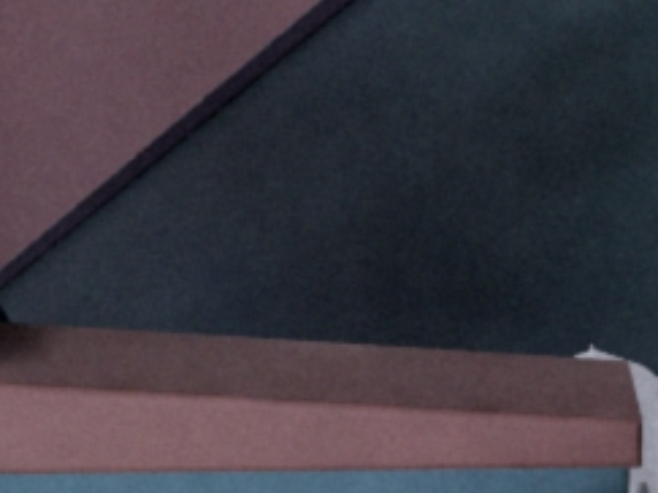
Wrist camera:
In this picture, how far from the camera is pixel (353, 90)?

It's about 48.4 cm away.

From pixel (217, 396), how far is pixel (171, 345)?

1.7 cm or so.

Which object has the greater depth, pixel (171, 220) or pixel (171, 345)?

Probably pixel (171, 220).

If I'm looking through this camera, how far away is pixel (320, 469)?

About 11.9 cm.

